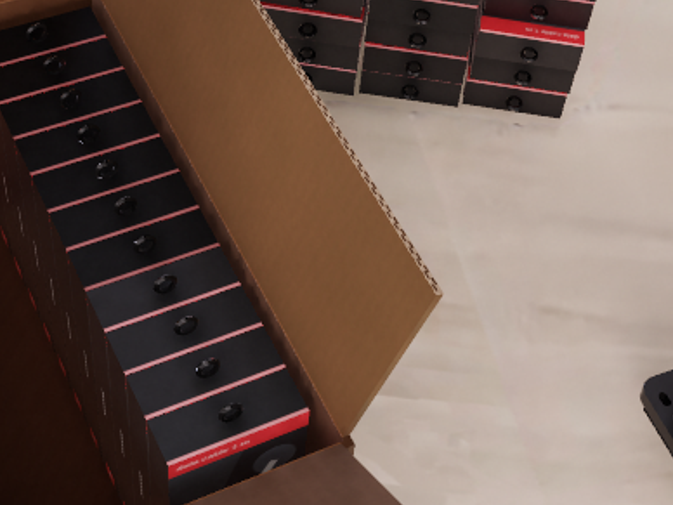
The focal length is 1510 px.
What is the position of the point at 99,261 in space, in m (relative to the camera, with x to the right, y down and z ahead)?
(-0.125, 0.005, 0.801)

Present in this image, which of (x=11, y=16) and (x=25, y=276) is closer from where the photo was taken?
(x=11, y=16)

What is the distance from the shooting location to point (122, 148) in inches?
33.38

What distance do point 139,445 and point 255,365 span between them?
0.08 m

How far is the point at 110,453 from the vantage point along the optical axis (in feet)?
2.94

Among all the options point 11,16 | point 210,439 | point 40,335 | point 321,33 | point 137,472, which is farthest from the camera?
point 321,33

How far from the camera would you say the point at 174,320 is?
0.78 meters

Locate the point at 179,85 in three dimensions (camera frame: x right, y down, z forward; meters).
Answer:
(-0.087, -0.093, 0.841)

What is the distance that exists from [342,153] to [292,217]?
2.17 inches

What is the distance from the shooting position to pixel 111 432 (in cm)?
86.3

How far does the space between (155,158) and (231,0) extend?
10.7 centimetres

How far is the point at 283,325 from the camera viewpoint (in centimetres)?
77.5

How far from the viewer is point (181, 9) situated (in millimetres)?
833

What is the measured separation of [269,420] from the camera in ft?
2.46

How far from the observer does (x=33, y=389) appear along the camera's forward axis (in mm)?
959

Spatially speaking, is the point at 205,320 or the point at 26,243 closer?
the point at 205,320

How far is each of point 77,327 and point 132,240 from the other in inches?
2.95
